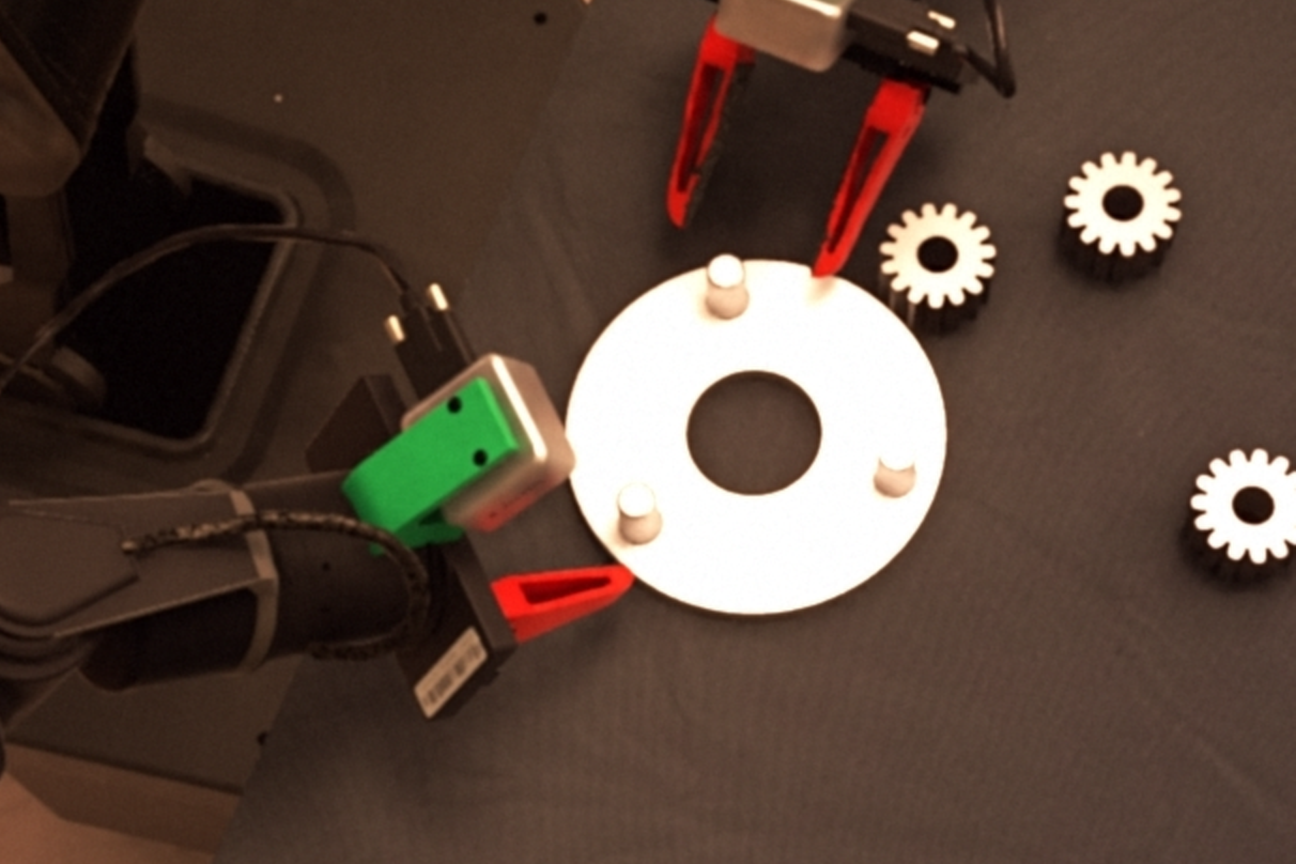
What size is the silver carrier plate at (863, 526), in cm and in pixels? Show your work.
Actual size ~ 13.7 cm
Edge pixels: (571, 402), (938, 476)
Size in pixels = sqrt((938 - 571)**2 + (476 - 402)**2) = 374 px
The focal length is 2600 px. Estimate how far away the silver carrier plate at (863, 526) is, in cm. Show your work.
Depth = focal length * actual size / size in pixels = 2600 * 13.7 / 374 = 95.2 cm
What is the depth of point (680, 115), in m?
1.00
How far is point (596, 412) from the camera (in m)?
0.96
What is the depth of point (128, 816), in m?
1.72
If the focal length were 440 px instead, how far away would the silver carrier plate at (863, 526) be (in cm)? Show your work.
Depth = focal length * actual size / size in pixels = 440 * 13.7 / 374 = 16.1 cm
